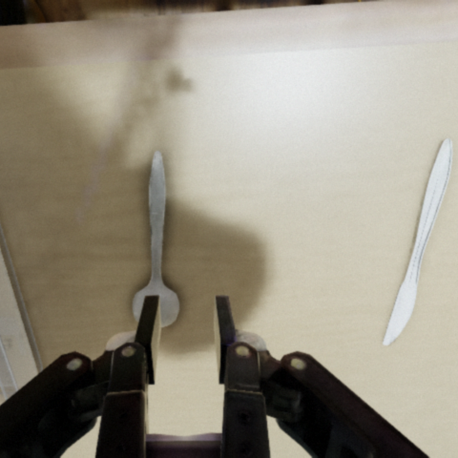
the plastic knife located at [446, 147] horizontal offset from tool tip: 6.6 inches to the right.
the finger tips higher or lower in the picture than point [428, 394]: Higher.
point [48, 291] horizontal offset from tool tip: 4.3 inches to the left.
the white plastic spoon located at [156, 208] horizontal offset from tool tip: 0.8 inches to the left.
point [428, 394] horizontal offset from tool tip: 8.5 inches to the right.
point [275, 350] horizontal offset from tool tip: 2.9 inches to the right.
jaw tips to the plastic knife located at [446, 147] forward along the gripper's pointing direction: 2.6 inches.
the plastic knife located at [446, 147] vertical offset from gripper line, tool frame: 3.1 inches up.
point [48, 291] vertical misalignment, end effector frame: 1.2 inches down.
